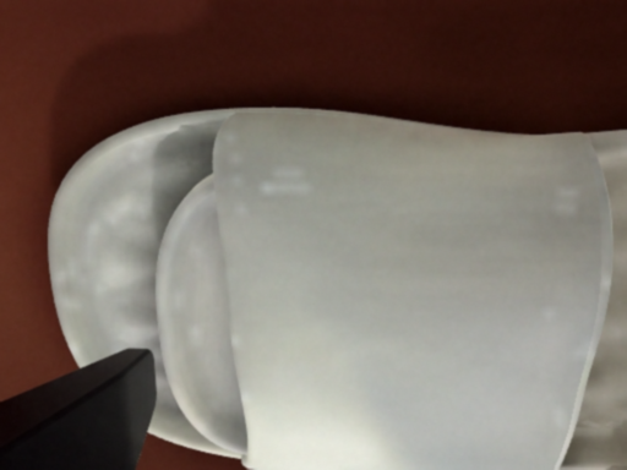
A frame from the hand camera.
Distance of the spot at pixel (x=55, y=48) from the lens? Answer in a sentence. It's roughly 15.6 cm from the lens.
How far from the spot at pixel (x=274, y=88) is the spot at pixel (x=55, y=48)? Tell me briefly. Somewhere around 5.4 cm.
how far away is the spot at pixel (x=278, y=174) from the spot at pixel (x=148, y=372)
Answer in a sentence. My estimate is 4.7 cm.
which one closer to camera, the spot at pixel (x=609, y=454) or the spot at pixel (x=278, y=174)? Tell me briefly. The spot at pixel (x=278, y=174), I think.
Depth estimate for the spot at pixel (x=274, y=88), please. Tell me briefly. 16.0 cm, roughly.
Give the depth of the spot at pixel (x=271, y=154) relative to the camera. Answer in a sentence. The depth is 13.3 cm.
